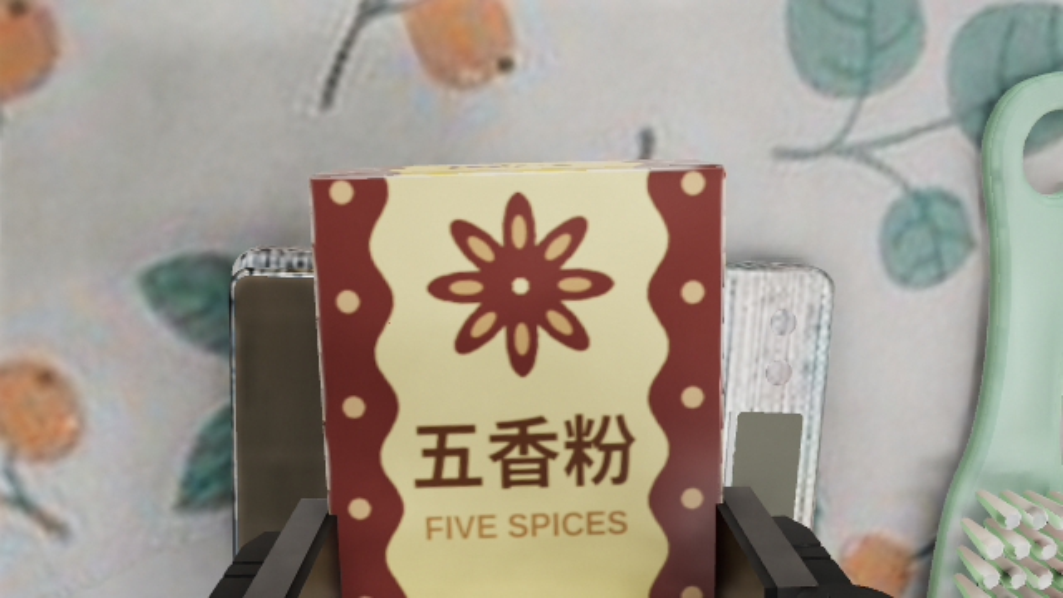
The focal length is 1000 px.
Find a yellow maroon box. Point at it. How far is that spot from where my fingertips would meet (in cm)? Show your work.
Where the fingertips would meet: at (527, 559), depth ≈ 15.2 cm
Yellow maroon box: at (479, 289), depth ≈ 13.8 cm
Ahead = object depth − fingertip depth = 13.8 − 15.2 = -1.4 cm
Right of the fingertips ≈ -0.7 cm
Down from the fingertips ≈ -4.1 cm
Total distance = √(ahead² + right² + down²) = √((-1.4)² + (-0.7)² + (-4.1)²) = 4.4 cm
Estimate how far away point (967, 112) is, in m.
0.215
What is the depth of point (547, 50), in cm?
20.8
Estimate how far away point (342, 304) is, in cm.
13.8
